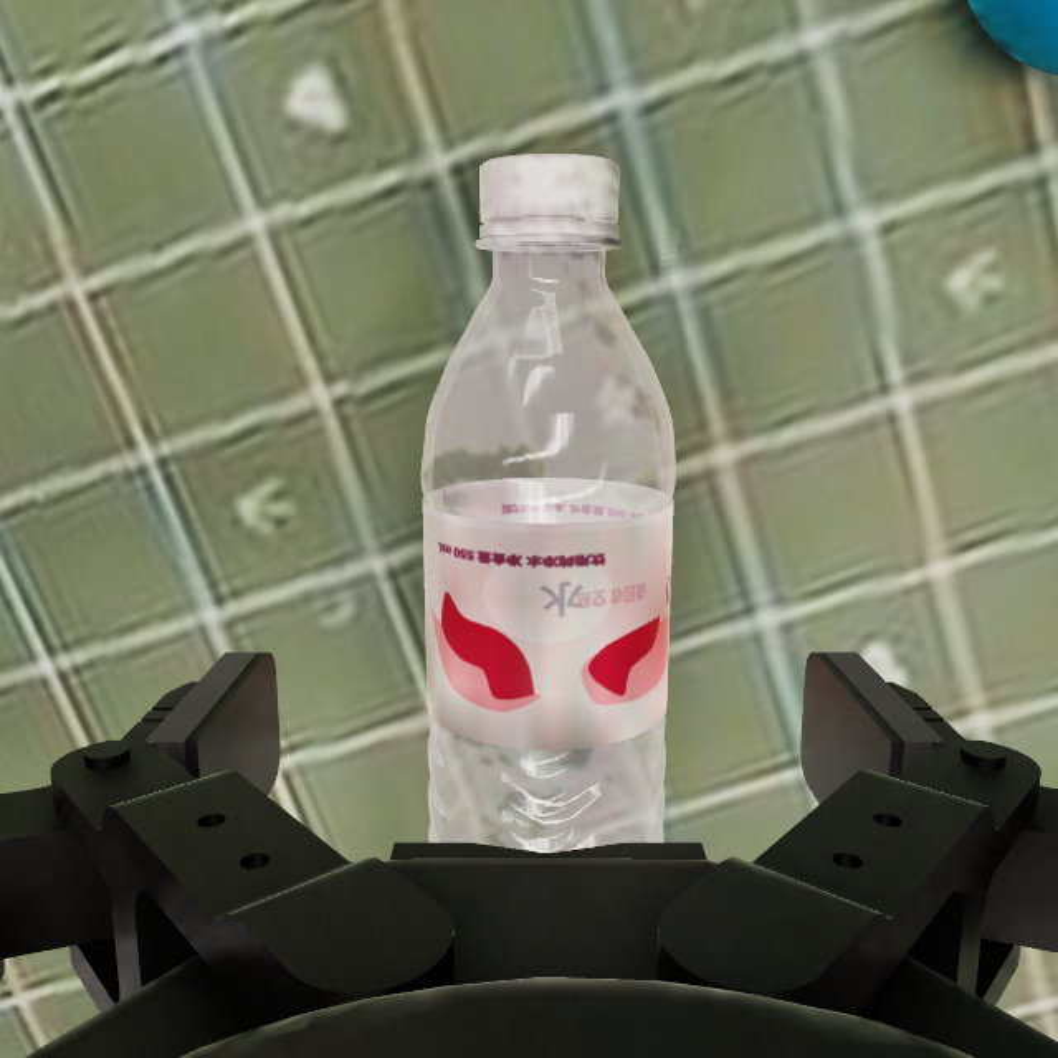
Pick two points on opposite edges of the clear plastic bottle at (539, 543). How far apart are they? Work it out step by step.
Real size ≈ 5.7 cm
Edge pixels: (423, 543), (672, 543)
Size in pixels = 672 − 423 = 249 px
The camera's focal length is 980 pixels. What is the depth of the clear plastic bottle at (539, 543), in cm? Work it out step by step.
Depth = focal length × real size ÷ size in pixels = 980 × 5.7 ÷ 249 = 22.4 cm
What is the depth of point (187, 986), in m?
0.08
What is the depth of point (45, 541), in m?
0.27
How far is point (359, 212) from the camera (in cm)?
25.0
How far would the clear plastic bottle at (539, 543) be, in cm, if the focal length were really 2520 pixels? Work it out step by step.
Depth = focal length × real size ÷ size in pixels = 2520 × 5.7 ÷ 249 = 57.7 cm
